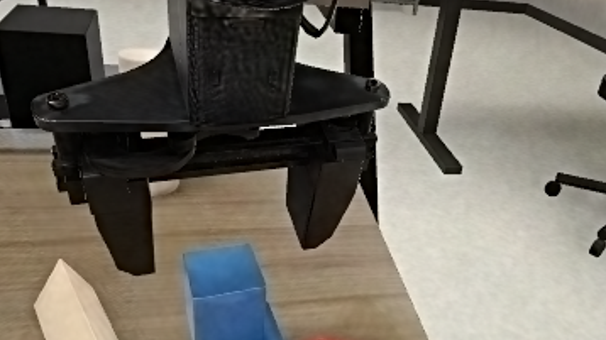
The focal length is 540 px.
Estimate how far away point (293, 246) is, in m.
0.323
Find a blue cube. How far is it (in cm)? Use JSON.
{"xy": [237, 291], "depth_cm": 19.8}
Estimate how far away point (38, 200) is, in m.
0.331
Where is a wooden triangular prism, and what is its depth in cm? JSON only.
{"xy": [63, 303], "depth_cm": 23.8}
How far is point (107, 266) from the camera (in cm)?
28.7
